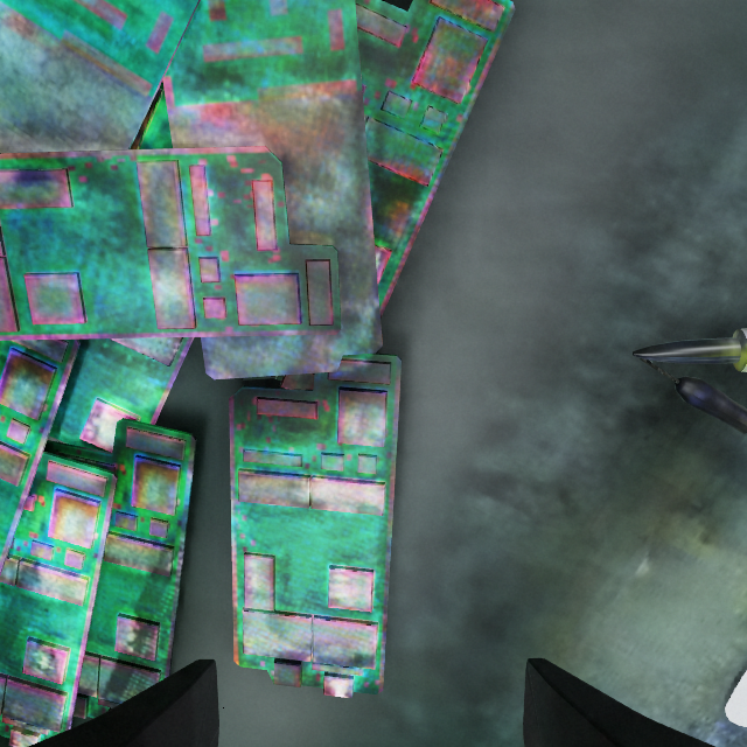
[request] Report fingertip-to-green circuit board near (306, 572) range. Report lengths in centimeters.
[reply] 7.3 centimeters.
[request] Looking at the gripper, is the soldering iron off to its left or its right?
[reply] Right.
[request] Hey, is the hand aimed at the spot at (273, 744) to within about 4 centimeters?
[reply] Nope.
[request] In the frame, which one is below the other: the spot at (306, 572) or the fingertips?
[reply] The fingertips.
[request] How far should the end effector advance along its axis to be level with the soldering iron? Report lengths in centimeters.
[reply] 4.0 centimeters.
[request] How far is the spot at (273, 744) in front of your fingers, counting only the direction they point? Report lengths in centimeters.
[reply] 7.6 centimeters.
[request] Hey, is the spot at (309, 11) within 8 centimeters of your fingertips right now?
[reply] Nope.
